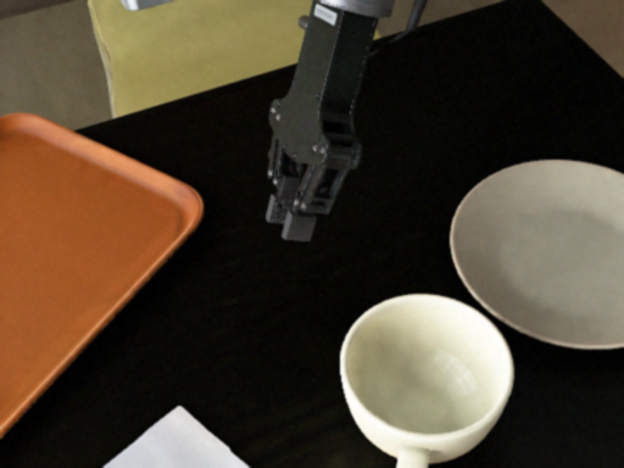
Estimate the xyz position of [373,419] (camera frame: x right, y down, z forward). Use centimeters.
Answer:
(3.5, 10.6, 52.3)

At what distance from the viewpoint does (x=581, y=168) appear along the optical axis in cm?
71.4

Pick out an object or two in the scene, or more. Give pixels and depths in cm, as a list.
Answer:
- white cup (411, 391): 60.2 cm

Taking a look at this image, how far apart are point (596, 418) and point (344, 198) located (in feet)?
0.84

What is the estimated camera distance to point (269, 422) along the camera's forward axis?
23.57 inches

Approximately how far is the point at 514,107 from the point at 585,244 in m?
0.16

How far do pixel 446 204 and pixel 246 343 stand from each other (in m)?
0.20

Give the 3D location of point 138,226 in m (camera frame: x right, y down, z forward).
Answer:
(-0.134, -0.006, 0.709)

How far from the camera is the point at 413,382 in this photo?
605 millimetres

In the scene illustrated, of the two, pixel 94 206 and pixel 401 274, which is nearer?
pixel 401 274

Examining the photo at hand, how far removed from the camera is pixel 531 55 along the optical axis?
33.06 inches

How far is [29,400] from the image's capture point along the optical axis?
0.59 m

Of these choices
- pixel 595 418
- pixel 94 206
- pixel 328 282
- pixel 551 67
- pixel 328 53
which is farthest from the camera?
pixel 551 67

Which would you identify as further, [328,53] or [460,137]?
[460,137]

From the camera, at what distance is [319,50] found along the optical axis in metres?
0.56

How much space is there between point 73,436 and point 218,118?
1.028 feet

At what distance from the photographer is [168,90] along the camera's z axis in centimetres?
127.6

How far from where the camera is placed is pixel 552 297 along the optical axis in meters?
0.65
